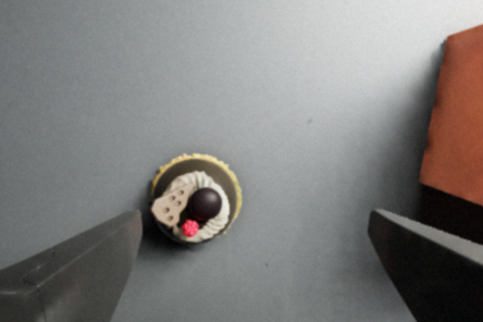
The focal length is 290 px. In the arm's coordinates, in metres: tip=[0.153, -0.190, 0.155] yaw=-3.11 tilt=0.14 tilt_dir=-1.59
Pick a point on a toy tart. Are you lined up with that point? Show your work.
Toy tart: at (181, 188)
Spot straight below the gripper: (241, 170)
Gap right in the picture ≈ -0.036 m
Gap up in the picture ≈ -0.001 m
Picture right, in the arm's axes = (cos(yaw), sin(yaw)) = (cos(-3.11), sin(-3.11)) = (-1.000, -0.032)
Picture up, in the arm's axes = (-sin(yaw), cos(yaw)) = (0.032, -1.000)
Move = gap right × picture right + gap up × picture up = -0.036 × (-1.000, -0.032) + (-0.001) × (0.032, -1.000) = (0.036, 0.002) m
Target = tip + move = (0.153, -0.190) + (0.036, 0.002) = (0.189, -0.188) m
Distance to move = √(0.036² + 0.002²) = 0.036 m
Lined up (within 0.02 m)? 0.036 ≥ 0.02, so no
